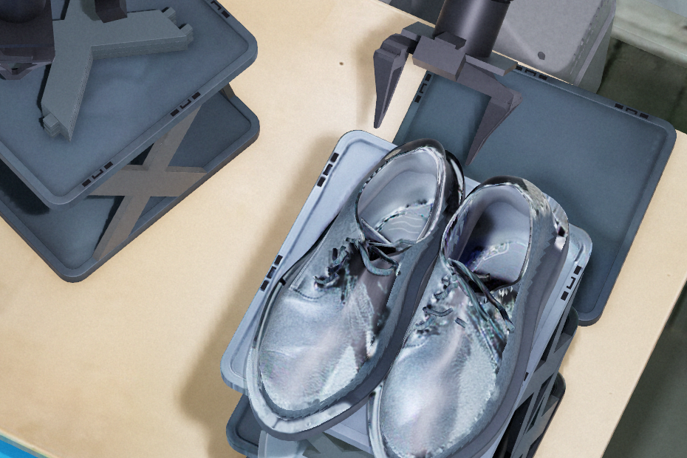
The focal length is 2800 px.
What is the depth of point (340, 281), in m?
2.356
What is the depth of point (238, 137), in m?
2.877
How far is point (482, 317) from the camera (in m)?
2.334
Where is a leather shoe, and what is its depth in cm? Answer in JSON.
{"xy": [339, 292], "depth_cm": 235.5}
